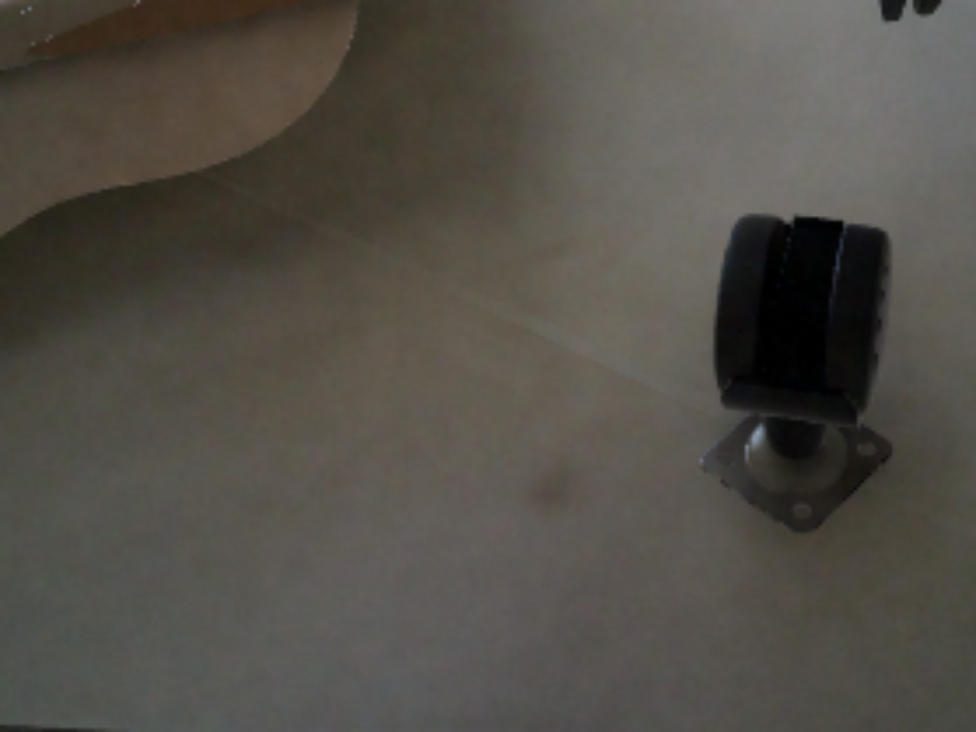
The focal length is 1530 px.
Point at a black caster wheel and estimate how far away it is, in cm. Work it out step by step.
Location: (792, 358)
Endpoints: (789, 528), (818, 217)
Size in the image = √((818 - 789)² + (528 - 217)²) = 312 px
Physical size ≈ 7.1 cm
Depth = focal length · physical size / size in the image = 1530 · 7.1 / 312 = 34.8 cm
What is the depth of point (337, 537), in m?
0.364
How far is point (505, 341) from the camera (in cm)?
40.4
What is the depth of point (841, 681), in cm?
31.7
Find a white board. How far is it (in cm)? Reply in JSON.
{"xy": [138, 26], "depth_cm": 38.3}
